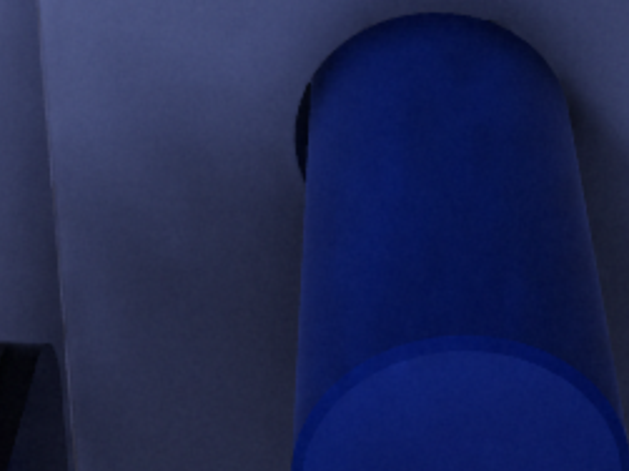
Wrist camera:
Q: What's the as-the-crow-flies distance from the blue peg at (432, 367) to the surface at (627, 179)?
A: 39 mm
Q: Can you estimate how far the surface at (514, 346) is from the surface at (246, 91)?
A: 38 mm
Q: The blue peg at (432, 367) is how far from the camera?
A: 98 mm
Q: Say whether the surface at (514, 346) is located less than 43 mm from the camera that shot this.
A: no
